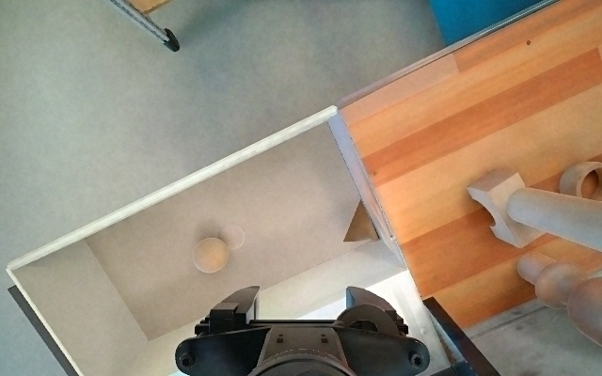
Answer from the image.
In the real world, how wide is the pale wooden ball in cm? Just the number.
Answer:
4
Of the pale wooden ball and the pale wooden block, which one is farther from the camera?
Answer:
pale wooden ball
